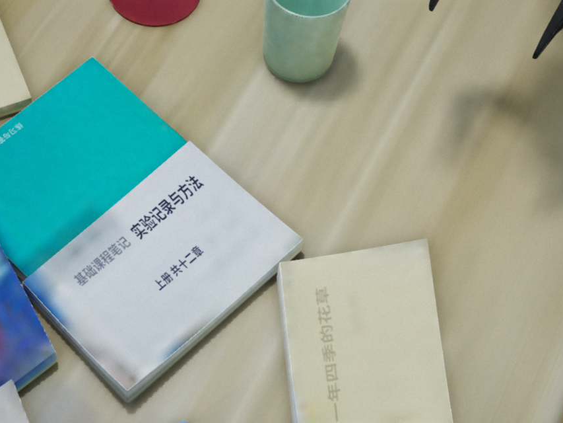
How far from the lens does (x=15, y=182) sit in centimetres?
114.6

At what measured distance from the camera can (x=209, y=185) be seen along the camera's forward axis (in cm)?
116.2

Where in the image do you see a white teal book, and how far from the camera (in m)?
(215,258), 1.127 m

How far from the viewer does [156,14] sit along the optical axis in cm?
127.1

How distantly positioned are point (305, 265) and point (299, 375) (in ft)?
0.33

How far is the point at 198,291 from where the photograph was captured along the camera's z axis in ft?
3.64

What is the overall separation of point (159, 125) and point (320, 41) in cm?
16.4

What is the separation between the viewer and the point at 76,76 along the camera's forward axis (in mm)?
1204

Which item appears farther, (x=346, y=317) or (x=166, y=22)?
(x=166, y=22)

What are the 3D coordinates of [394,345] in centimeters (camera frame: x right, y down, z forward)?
(9.4, 11.2, 109.9)

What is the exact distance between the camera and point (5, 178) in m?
1.15

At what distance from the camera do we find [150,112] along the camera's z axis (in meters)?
1.20

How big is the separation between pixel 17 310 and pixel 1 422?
0.10m

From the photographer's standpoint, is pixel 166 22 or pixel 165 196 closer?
pixel 165 196

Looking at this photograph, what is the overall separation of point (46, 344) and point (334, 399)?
0.24m

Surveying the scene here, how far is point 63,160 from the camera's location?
116.2 cm

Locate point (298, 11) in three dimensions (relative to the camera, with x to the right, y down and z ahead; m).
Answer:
(0.016, -0.191, 1.261)

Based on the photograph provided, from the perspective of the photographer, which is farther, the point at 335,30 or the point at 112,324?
the point at 335,30
